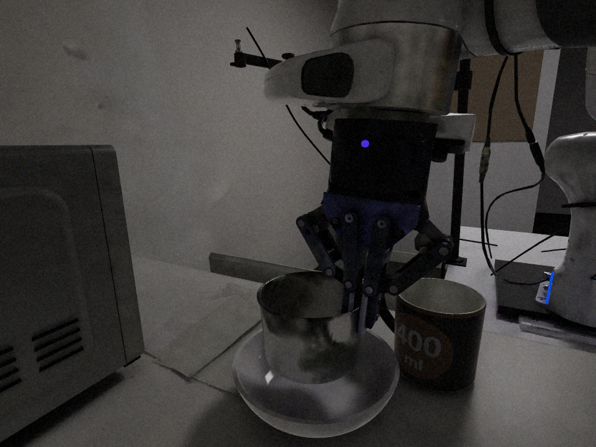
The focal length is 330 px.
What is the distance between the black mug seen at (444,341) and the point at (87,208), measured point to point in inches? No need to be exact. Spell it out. fourteen inches
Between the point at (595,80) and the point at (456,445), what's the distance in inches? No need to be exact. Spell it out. twenty-five inches
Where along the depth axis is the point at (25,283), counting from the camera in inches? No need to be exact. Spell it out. eleven inches
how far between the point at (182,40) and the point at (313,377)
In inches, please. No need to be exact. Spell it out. sixty-eight inches
